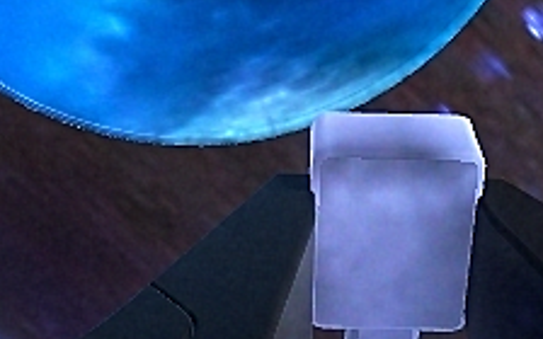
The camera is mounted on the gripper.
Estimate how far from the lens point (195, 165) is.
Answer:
7 in.
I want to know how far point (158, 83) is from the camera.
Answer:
6 in.
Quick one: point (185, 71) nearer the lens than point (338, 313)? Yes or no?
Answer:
No.
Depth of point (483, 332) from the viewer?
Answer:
4 in.
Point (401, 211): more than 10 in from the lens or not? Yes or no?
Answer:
No.
